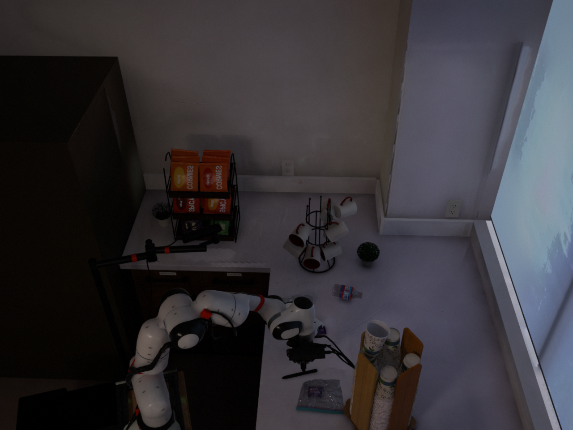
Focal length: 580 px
Q: For this image, determine the depth of the small potted plant @ (369, 260).
A: 9.6 ft.
Q: Of the spot at (140, 359) and the clear zip bag @ (324, 393), which one is farther from the camera?
A: The clear zip bag @ (324, 393).
Q: does the camera sit more than 22 ft from the small clear bottle @ (337, 293)
A: No.
Q: farther from camera: the hanging mugs @ (337, 231) or the wooden cup holder @ (363, 410)?
A: The hanging mugs.
